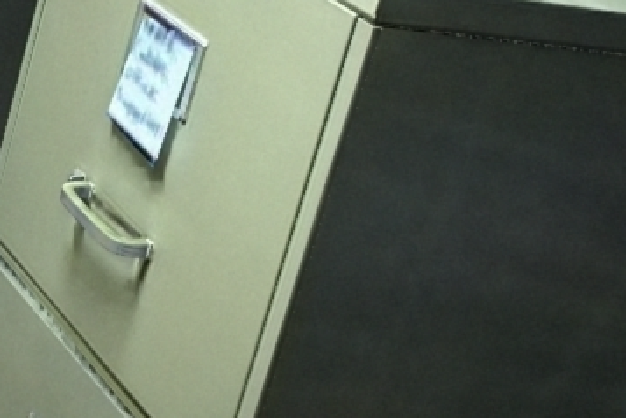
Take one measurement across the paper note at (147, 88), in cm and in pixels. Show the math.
Actual size ≈ 7.8 cm
Edge pixels: (129, 141), (168, 29)
Size in the image = √((168 − 129)² + (141 − 29)²) = 119 px
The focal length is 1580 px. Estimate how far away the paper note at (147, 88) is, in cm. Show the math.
Distance = focal length × actual size ÷ size in the image = 1580 × 7.8 ÷ 119 = 103.6 cm
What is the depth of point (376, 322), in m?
0.939
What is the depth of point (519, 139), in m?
0.948
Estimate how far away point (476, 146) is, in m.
0.930
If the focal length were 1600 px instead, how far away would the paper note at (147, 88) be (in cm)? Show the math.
Distance = focal length × actual size ÷ size in the image = 1600 × 7.8 ÷ 119 = 104.9 cm
